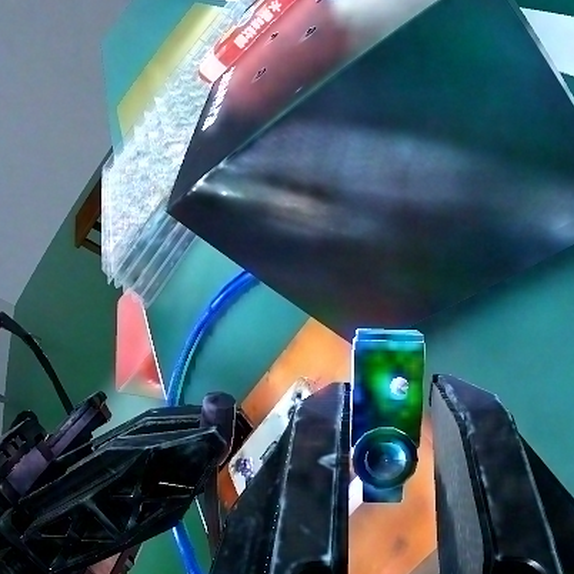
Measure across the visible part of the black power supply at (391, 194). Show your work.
Physical size ~ 15.6 cm
Edge pixels: (291, 4), (450, 306)
Apparent size = sqrt((450 - 291)**2 + (306 - 4)**2) = 341 px
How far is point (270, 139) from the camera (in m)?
0.183
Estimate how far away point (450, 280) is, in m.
0.234
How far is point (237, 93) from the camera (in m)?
0.230
